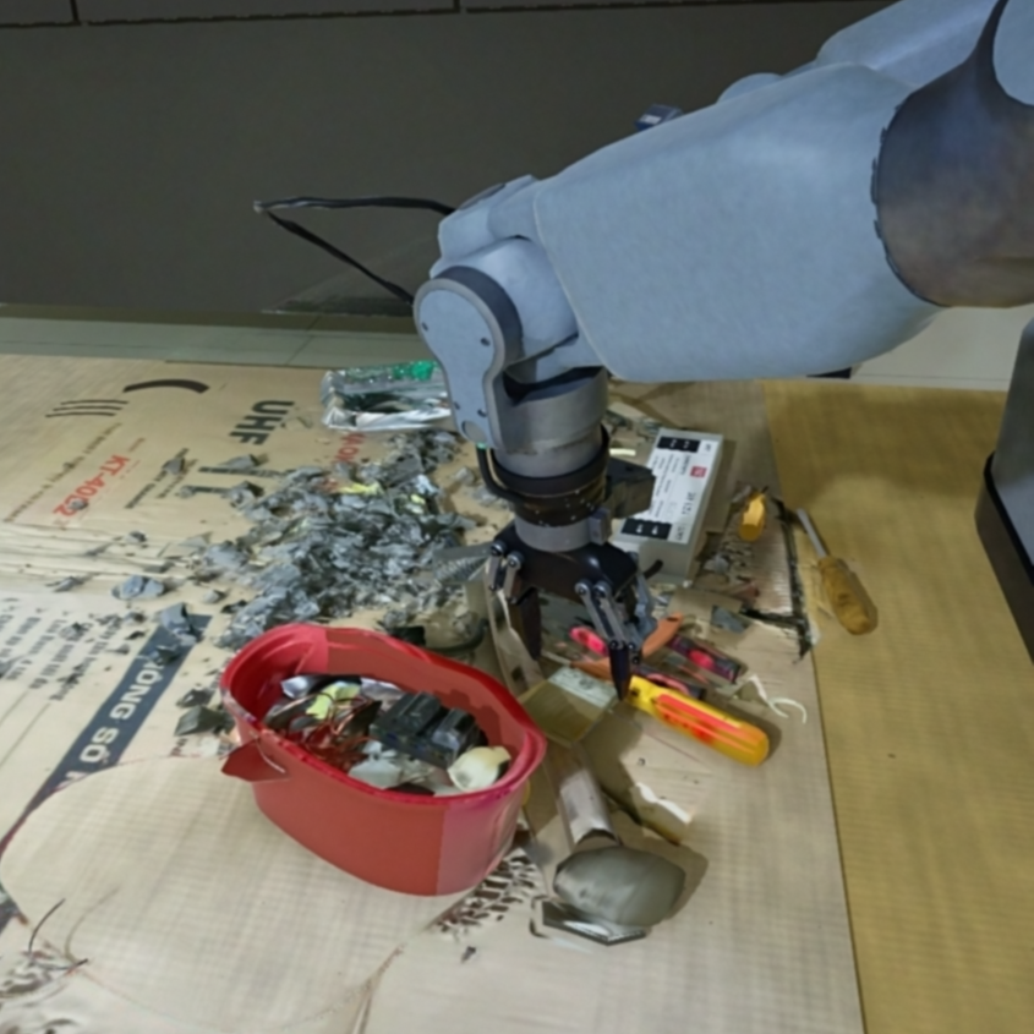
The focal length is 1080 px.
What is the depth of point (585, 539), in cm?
63.5
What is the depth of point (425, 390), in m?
1.268
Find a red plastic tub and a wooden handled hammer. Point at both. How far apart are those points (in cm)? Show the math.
Red plastic tub: at (475, 822), depth: about 59.4 cm
Wooden handled hammer: at (575, 771), depth: about 67.3 cm
Difference across the image: about 6.8 cm
Depth difference = 67.3 - 59.4 = 7.9 cm
Straight-line distance = sqrt(difference across the image^2 + depth difference^2) = sqrt(6.8^2 + 7.9^2) = 10.4 cm
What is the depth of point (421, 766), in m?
0.638
